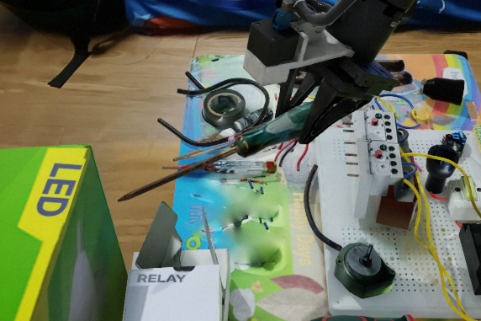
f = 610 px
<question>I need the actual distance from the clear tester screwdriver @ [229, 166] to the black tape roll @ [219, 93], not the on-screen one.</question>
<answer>13 cm</answer>
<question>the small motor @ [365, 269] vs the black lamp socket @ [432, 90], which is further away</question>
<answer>the black lamp socket</answer>
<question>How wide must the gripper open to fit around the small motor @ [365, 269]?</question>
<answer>6 cm</answer>
